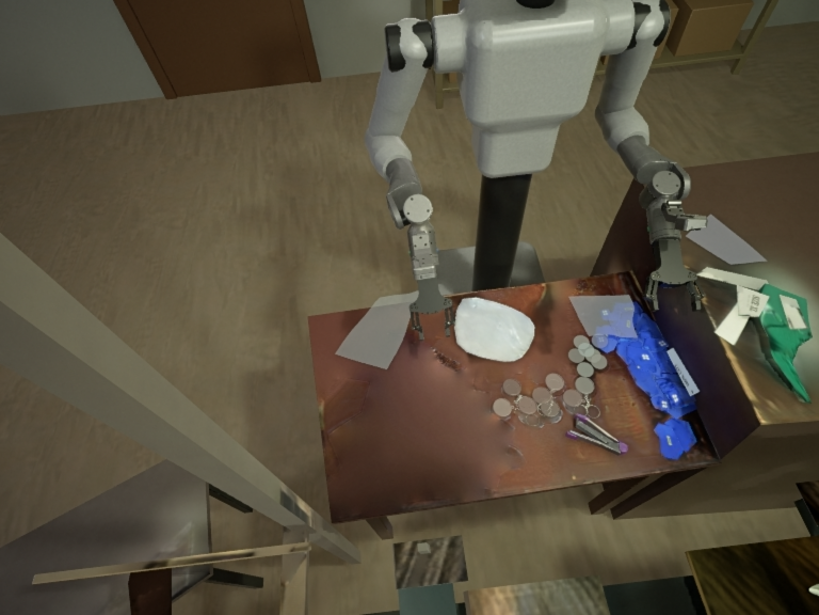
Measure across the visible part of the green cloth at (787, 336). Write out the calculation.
Physical size ≈ 21.1 cm
Edge pixels: (780, 289), (796, 395)
Apparent size = √((796 − 780)² + (395 − 289)²) = 107 px
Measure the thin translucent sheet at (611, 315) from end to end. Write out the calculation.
Physical size ≈ 12.7 cm
Edge pixels: (579, 317), (633, 315)
Apparent size = √((633 − 579)² + (317 − 315)²) = 54 px
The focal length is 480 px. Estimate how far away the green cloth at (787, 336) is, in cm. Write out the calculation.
Distance from the camera = focal length × physical size / apparent size = 480 × 21.1 / 107 = 94.7 cm
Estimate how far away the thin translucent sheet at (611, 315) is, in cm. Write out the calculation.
Distance from the camera = focal length × physical size / apparent size = 480 × 12.7 / 54 = 112.9 cm
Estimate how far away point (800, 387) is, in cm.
85.2
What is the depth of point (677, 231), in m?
0.98
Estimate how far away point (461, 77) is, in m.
1.02
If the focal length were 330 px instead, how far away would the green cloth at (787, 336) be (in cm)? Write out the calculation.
Distance from the camera = focal length × physical size / apparent size = 330 × 21.1 / 107 = 65.1 cm
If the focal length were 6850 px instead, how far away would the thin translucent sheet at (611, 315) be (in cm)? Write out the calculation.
Distance from the camera = focal length × physical size / apparent size = 6850 × 12.7 / 54 = 1611.0 cm
